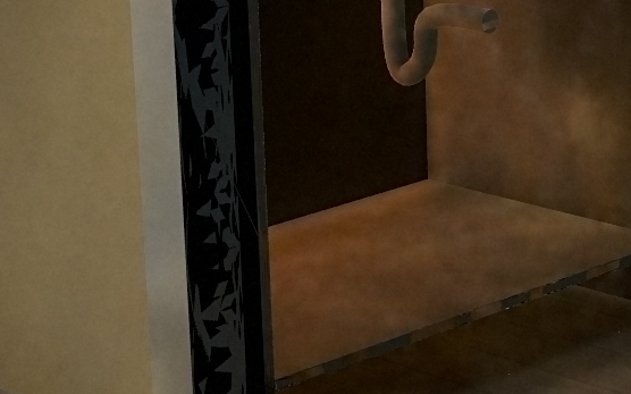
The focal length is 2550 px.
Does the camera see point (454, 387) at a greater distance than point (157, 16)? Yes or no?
Yes

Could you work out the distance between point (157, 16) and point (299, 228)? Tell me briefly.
Measured in 3D, the distance from point (157, 16) to point (299, 228) is 3.1 ft.

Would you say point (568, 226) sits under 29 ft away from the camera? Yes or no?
Yes

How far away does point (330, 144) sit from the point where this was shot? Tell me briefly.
The z-distance from the camera to point (330, 144) is 13.6 ft.

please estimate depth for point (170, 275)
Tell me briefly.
Looking through the camera, point (170, 275) is about 10.8 ft away.

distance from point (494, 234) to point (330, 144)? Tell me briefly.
The distance of point (494, 234) from point (330, 144) is about 1.1 ft.

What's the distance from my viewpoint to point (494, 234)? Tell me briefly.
The depth of point (494, 234) is 13.1 ft.

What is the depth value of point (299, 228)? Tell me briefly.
Looking through the camera, point (299, 228) is about 13.3 ft away.

